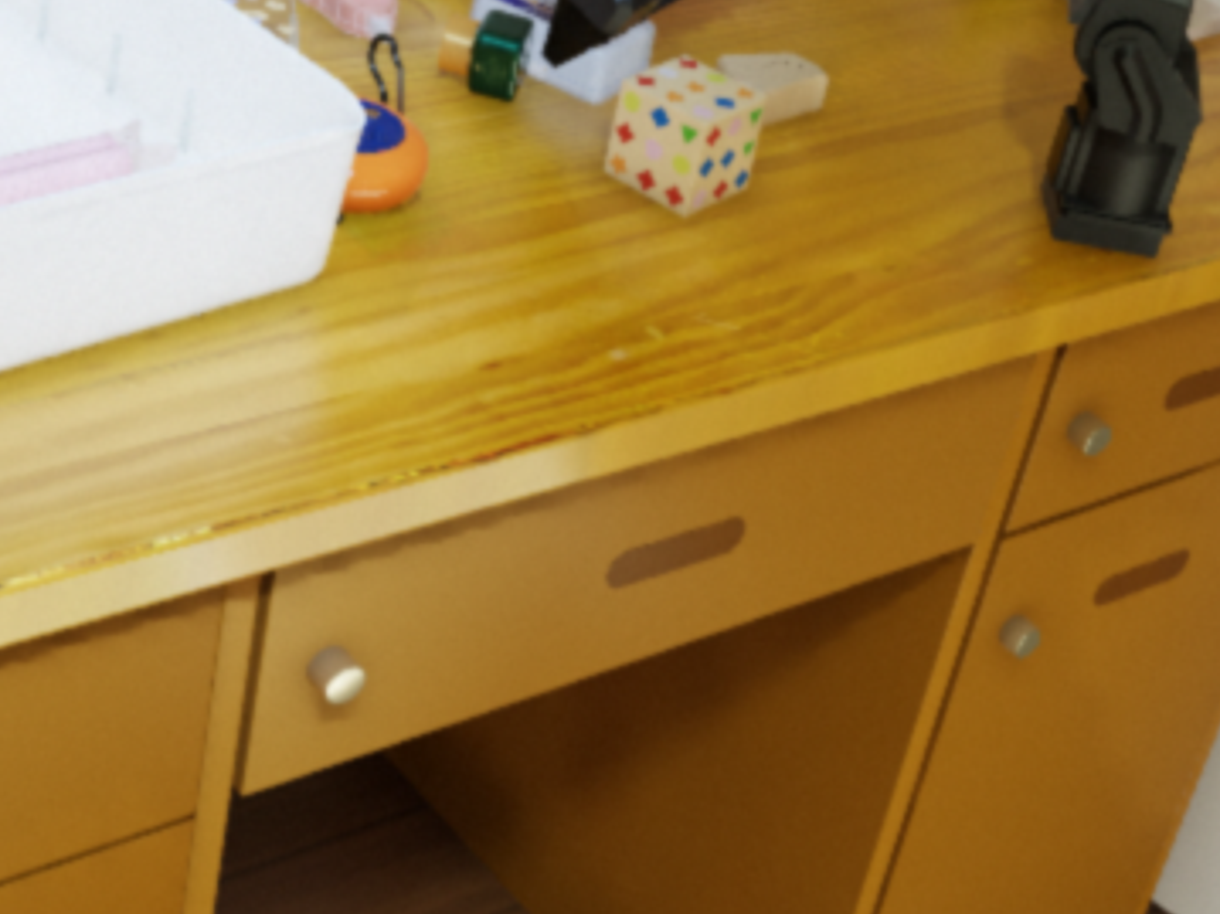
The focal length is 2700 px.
How broad is the cube located at (701, 113)?
Options: 0.11 m | 0.06 m | 0.04 m | 0.08 m
0.08 m

How much is the distance from the door located at (1031, 722) to the cube located at (701, 113)?
Options: 0.52 m | 0.93 m | 1.65 m
0.52 m

Estimate the distance from the camera to the door located at (1031, 722).
Options: 3.21 m | 0.94 m | 0.51 m | 1.74 m
1.74 m

